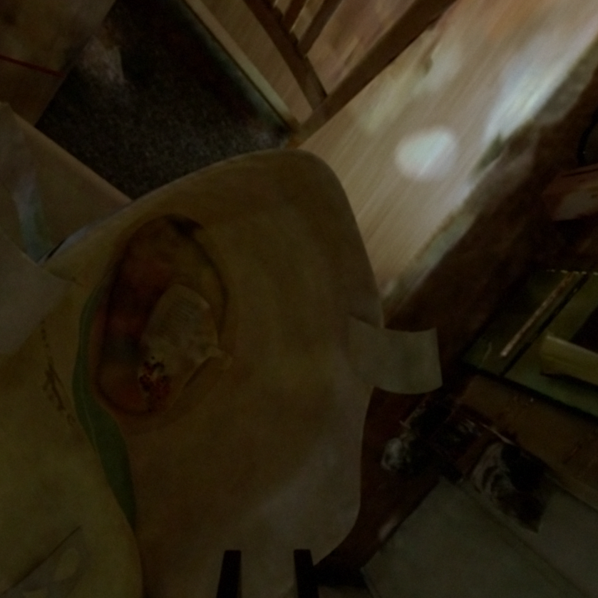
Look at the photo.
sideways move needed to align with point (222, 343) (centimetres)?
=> left: 7.1
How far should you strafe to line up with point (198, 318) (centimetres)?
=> left: 9.3
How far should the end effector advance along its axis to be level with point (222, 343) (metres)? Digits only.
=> 0.325
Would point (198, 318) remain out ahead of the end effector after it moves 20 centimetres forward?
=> yep
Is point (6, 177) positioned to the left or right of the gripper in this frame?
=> left
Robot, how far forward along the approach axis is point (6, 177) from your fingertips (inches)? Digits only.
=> 2.6
